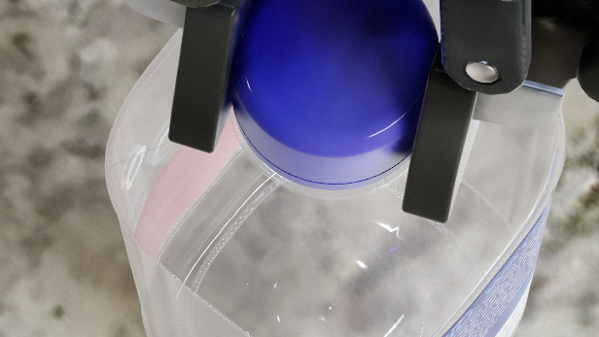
The z-distance from the camera to the spot at (201, 88) is 50.8 cm.
Straight-line distance, the spot at (441, 136) to the spot at (67, 171): 22.0 cm.
The distance from the camera to the spot at (441, 136) is 50.0 cm.
Depth-wise, of the spot at (67, 171) and the spot at (520, 49), the nearer is the spot at (520, 49).
In terms of distance to the camera, between the spot at (188, 118) and the spot at (76, 240) the larger belongs to the spot at (76, 240).
A straight line from the spot at (188, 118) to the spot at (76, 240) would be 19.4 cm long.
Along the camera's viewing axis, the spot at (426, 218) is 51.8 cm out.
